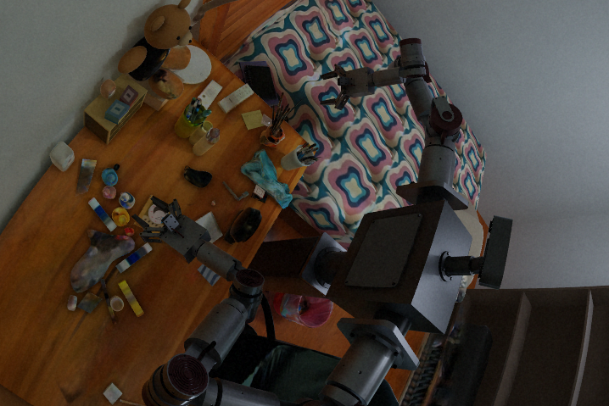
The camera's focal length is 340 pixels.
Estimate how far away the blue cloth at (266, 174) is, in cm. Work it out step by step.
Actual size: about 18.9 cm
Edges: (251, 159), (291, 199)
Size in the image = sqrt((291 - 251)^2 + (199 - 159)^2) = 57 px
Distance = focal length * actual size / size in the image = 340 * 18.9 / 57 = 112.7 cm
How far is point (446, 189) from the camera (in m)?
0.80
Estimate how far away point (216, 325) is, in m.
0.55
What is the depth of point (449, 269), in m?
0.70
